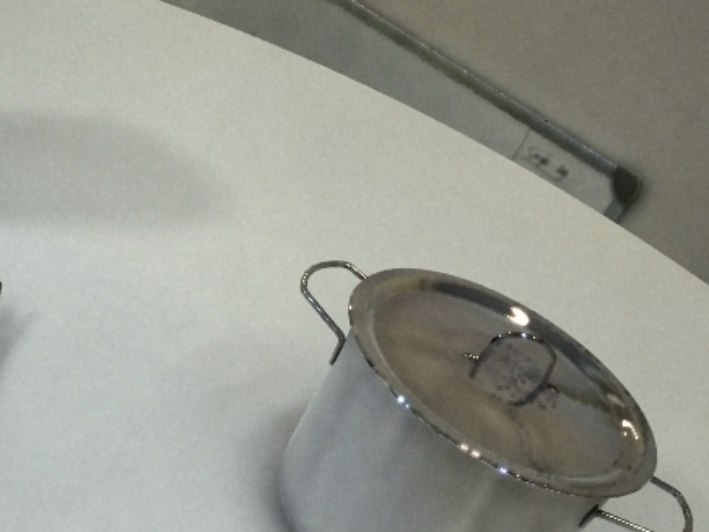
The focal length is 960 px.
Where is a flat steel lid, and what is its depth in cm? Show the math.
Pixel: (522, 422)
Endpoints: (356, 285), (649, 481)
Size in the image = √((649 - 356)² + (481 - 285)²) = 353 px
Physical size ≈ 9.8 cm
Depth = focal length · physical size / size in the image = 960 · 9.8 / 353 = 26.7 cm
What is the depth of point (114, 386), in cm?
32.0
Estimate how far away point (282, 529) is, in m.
0.30
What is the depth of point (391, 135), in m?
0.64
